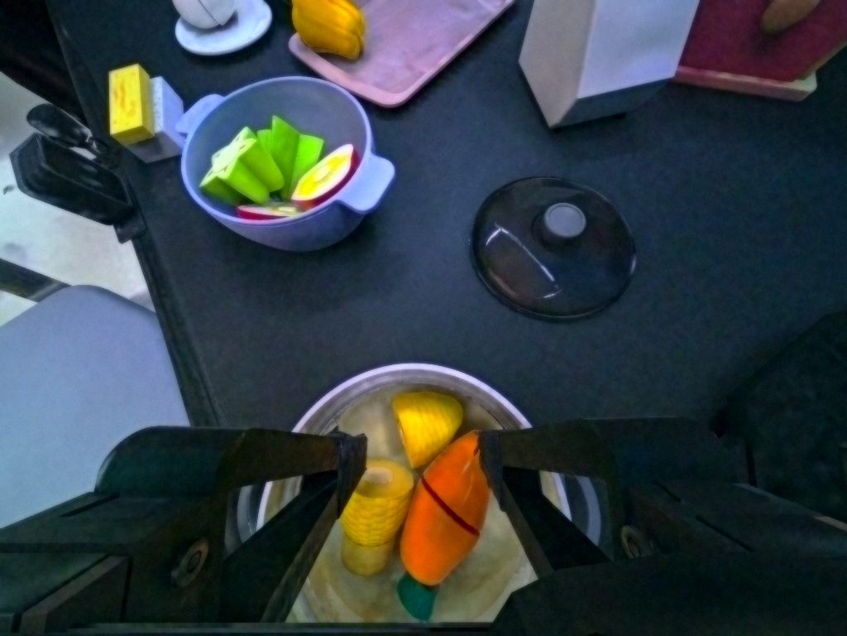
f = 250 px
<question>How far left or right should I steer the arm to line up with the dark lid? Tell me briefly.</question>
<answer>0.082 m right, roughly.</answer>
<question>How far should the end effector advance along its axis to be level with the dark lid? Tell me briefly.</question>
<answer>Approximately 0.052 m.</answer>
<question>Estimate the distance from the fingertips to the yellow block near x=124, y=109. Tell me briefly.</question>
<answer>0.340 m away.</answer>
<question>how much distance between gripper fingers and the spot at x=232, y=224
Tell me briefly.</question>
<answer>About 0.157 m straight-line.</answer>
